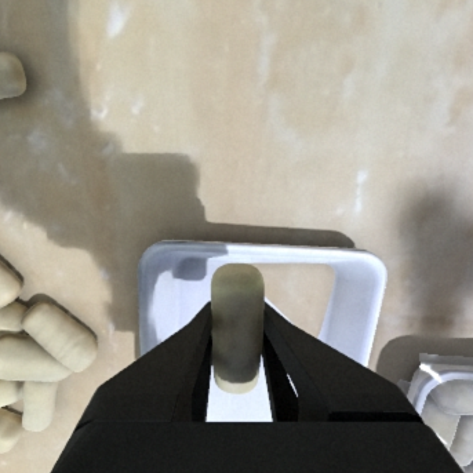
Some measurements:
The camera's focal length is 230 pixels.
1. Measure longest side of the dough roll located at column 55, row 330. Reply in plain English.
close to 0.064 m
